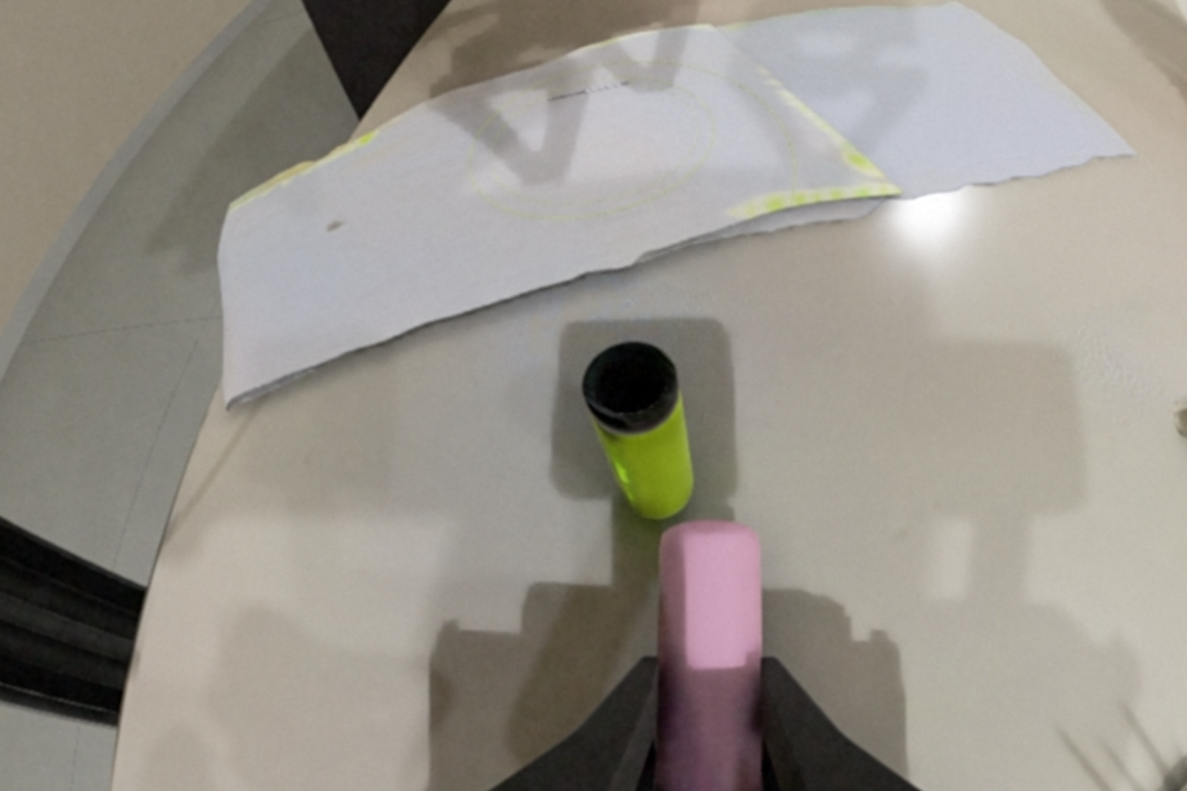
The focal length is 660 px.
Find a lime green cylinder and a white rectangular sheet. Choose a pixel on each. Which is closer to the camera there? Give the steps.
Lime green cylinder: at (624, 390), depth: about 13.1 cm
White rectangular sheet: at (441, 233), depth: about 19.6 cm
Compare the depths: 13.1 < 19.6
Closer to the camera: lime green cylinder
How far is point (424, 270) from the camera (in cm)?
19.0
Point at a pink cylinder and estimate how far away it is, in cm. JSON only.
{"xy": [705, 732], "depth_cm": 9.8}
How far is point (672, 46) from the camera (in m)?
0.235
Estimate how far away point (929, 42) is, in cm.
23.5
